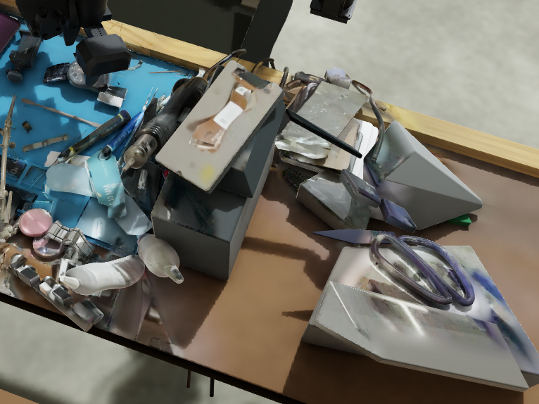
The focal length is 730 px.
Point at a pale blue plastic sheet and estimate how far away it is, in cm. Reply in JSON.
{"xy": [69, 177], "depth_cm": 99.2}
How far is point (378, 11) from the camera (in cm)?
215.1
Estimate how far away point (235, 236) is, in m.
0.850
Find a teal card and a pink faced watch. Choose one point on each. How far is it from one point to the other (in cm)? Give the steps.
Teal card: pixel (103, 179), depth ≈ 98.4 cm
Pink faced watch: pixel (39, 221), depth ≈ 93.7 cm
Gap in the image plane ≈ 9.2 cm
Depth gap = 98.4 − 93.7 = 4.7 cm
Distance = √(gap in the image plane² + depth gap²) = √(9.2² + 4.7²) = 10.3 cm
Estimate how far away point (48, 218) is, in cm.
94.1
